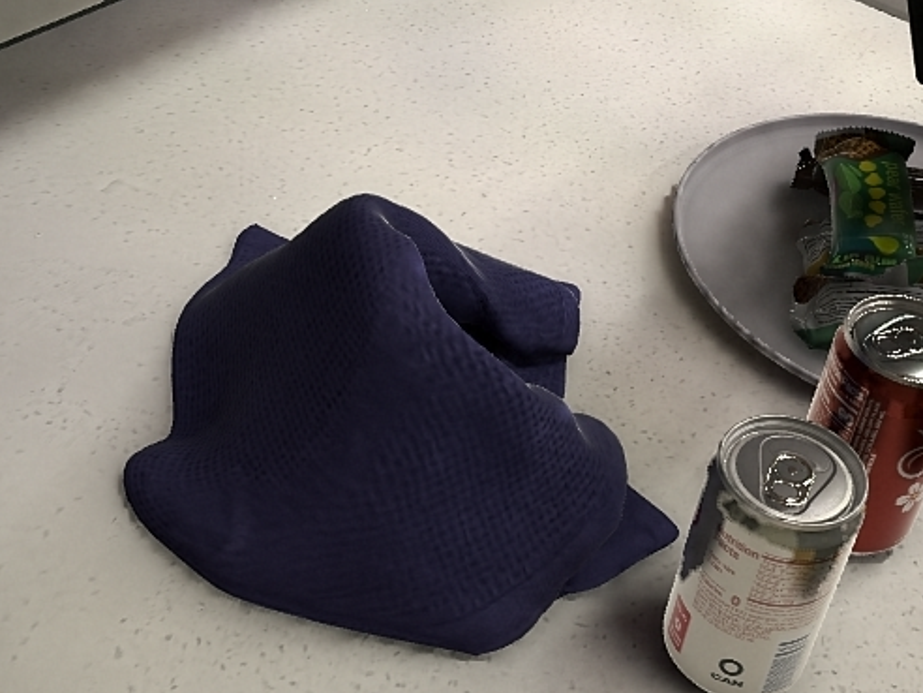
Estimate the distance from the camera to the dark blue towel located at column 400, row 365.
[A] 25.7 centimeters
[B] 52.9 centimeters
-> B
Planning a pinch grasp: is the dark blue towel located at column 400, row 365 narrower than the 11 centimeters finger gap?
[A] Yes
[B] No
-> B
